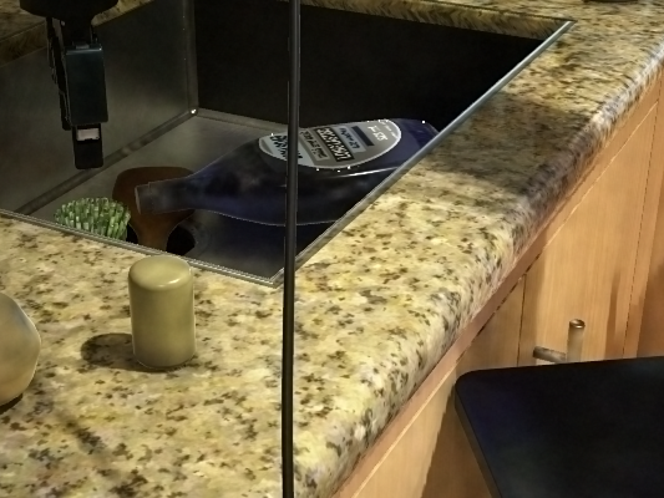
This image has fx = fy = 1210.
(1) camera to the beige cylinder seen at 158,301 distance pls
[m] Roughly is fine. Tell me briefly.
Solution: I'd say 0.54m.
(2) the depth at the spot at pixel 233,72? [m] Roughly is fine. Tell me briefly.
Solution: Depth: 1.24m.
(3) Depth estimate for the spot at pixel 264,474, please. [m] Roughly is fine. Tell me briefly.
Solution: 0.50m from the camera.
(4) How far does the camera sit from the spot at pixel 378,147? [m] Roughly is fine. Tell me briefly.
Solution: 1.06m from the camera.
(5) Which is farther out, the spot at pixel 655,466 or the spot at pixel 62,65? Tell me briefly.
Solution: It's the spot at pixel 62,65.
(6) Estimate depth: the spot at pixel 442,191. [m] Roughly is fine. Tell me briefly.
Solution: I'd say 0.74m.
(7) Estimate the distance that separates the spot at pixel 264,474 and the beige cylinder seen at 158,301. [m] Roughly is fine. Tell me briefly.
Solution: About 0.10m, straight-line.
